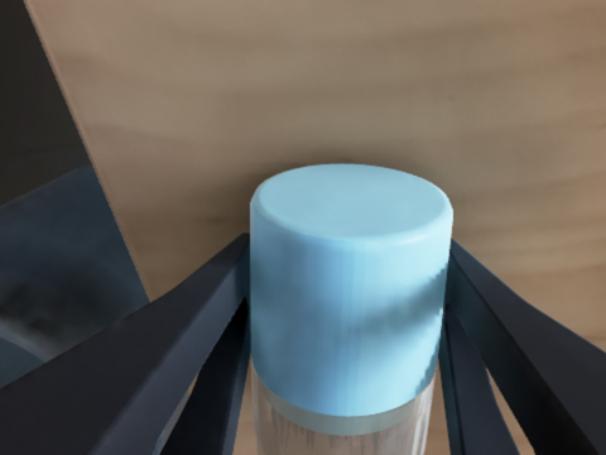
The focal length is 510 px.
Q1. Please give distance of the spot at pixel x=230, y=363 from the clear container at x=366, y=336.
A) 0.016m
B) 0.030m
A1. B)

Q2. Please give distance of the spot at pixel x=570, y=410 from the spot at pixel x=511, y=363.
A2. 0.014m

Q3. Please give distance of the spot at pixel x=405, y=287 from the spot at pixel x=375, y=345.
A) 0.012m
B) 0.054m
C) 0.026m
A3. A)

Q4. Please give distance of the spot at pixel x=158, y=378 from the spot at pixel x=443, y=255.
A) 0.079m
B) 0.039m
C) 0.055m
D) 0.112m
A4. C)

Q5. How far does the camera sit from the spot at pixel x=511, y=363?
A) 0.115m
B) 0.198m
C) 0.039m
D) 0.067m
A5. D)

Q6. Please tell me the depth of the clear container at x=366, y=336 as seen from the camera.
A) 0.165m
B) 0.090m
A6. B)

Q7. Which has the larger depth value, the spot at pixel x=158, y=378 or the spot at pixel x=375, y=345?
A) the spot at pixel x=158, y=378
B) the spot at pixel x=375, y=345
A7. B)

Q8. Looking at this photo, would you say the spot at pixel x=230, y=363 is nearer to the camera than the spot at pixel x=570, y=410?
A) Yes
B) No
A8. B)

